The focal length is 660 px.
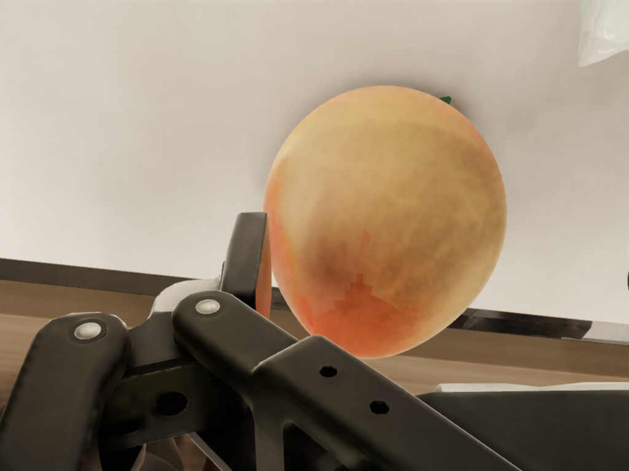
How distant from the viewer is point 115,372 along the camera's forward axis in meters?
0.100

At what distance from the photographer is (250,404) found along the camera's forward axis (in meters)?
0.095

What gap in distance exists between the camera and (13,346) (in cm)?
48.2

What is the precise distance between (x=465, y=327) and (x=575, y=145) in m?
0.632

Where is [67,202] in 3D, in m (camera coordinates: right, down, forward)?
(-0.093, -0.012, 0.250)

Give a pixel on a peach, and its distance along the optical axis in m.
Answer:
[421,216], 0.163 m

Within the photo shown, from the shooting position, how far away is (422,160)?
0.167 m

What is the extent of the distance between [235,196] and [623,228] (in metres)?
0.147

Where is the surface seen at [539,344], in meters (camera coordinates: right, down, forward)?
(0.169, 0.082, 0.497)

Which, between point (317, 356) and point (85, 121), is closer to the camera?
point (317, 356)

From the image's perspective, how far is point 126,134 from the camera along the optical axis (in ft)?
0.734

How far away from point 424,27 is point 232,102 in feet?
0.211

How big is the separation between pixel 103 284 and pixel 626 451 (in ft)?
4.072

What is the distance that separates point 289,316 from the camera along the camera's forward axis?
1.585ft

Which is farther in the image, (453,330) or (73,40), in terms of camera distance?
(453,330)

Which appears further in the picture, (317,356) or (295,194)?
(295,194)

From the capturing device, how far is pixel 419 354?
47.7 cm

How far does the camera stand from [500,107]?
210 millimetres
